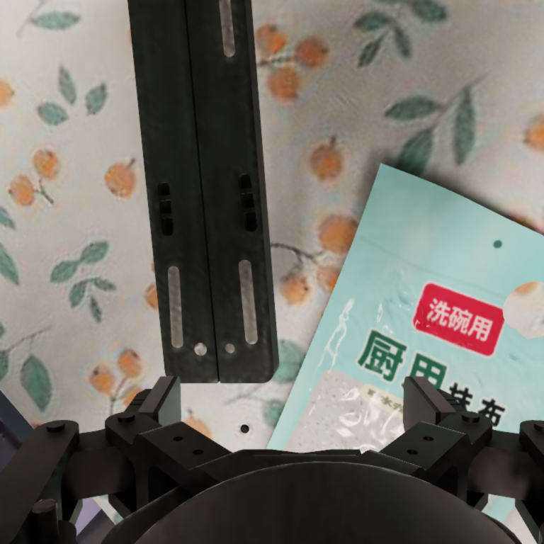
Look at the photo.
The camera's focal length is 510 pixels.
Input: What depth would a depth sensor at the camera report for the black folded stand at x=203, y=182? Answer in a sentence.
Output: Relative to the camera, the black folded stand at x=203, y=182 sits at a depth of 258 millimetres.
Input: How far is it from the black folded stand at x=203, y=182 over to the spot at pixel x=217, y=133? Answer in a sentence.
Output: The actual distance between the black folded stand at x=203, y=182 and the spot at pixel x=217, y=133 is close to 25 millimetres.
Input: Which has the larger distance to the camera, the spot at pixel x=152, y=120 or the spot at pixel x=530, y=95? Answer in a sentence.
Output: Checking the spot at pixel x=152, y=120 against the spot at pixel x=530, y=95, the farther from the camera turns out to be the spot at pixel x=530, y=95.
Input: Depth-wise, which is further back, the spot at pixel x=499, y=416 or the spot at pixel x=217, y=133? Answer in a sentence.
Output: Of the spot at pixel x=499, y=416 and the spot at pixel x=217, y=133, the more distant from the viewpoint is the spot at pixel x=499, y=416.
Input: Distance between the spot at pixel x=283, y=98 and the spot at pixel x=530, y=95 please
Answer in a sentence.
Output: The 3D distance between the spot at pixel x=283, y=98 and the spot at pixel x=530, y=95 comes to 153 millimetres.
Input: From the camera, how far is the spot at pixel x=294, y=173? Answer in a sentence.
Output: The z-distance from the camera to the spot at pixel x=294, y=173 is 344 millimetres.
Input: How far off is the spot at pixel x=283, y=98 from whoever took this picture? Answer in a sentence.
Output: From where the picture was taken, the spot at pixel x=283, y=98 is about 339 millimetres away.
